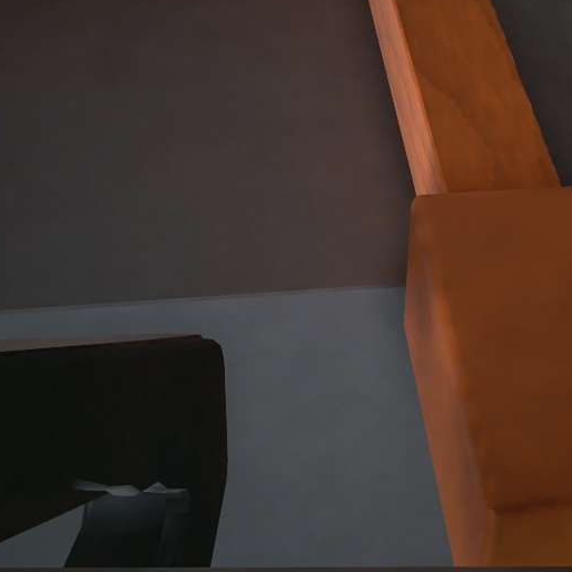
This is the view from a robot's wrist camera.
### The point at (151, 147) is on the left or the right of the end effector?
left

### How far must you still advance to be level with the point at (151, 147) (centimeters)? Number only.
4.5

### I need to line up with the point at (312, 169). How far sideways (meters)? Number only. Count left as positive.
0.021

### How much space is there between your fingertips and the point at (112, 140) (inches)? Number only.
2.6

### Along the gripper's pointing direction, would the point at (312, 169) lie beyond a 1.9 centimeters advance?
Yes

